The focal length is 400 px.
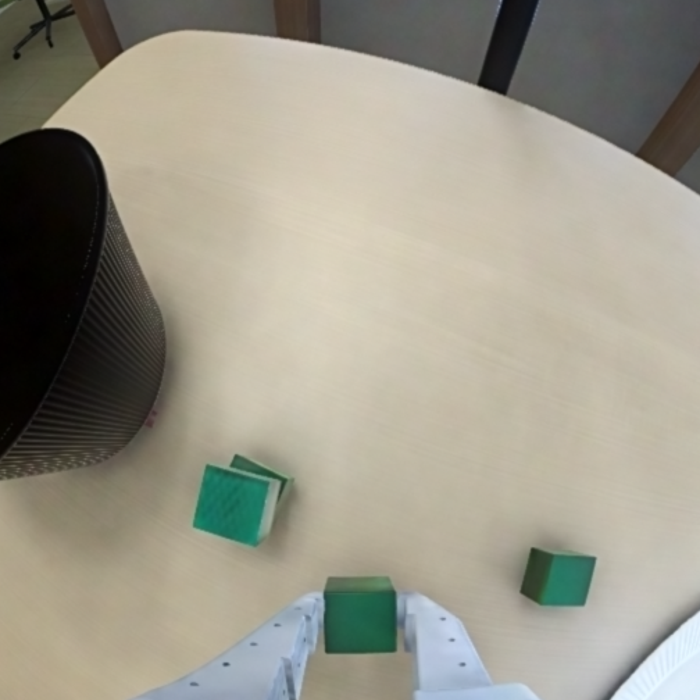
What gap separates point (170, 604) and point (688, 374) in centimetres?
26.8

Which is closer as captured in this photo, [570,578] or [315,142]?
[570,578]

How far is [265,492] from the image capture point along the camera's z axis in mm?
109

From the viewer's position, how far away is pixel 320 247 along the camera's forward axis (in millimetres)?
180

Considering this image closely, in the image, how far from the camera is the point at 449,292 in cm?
17.3

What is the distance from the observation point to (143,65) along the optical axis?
0.770ft

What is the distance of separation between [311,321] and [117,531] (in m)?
0.12

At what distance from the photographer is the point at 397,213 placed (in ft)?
0.61

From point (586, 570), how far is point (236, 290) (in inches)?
7.23

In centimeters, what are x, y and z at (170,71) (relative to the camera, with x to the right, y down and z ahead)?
(-13.8, -20.4, 23.0)

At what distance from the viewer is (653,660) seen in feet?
0.36

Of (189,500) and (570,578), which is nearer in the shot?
(570,578)

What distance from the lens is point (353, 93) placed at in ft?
0.71

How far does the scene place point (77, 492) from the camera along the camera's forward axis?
5.66 inches

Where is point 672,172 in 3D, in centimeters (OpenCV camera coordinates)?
(73.7, -38.9, 64.5)

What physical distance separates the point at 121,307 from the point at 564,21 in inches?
35.44

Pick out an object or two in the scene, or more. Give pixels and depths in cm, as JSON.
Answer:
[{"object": "green cube", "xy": [365, 609], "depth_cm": 9.7}]
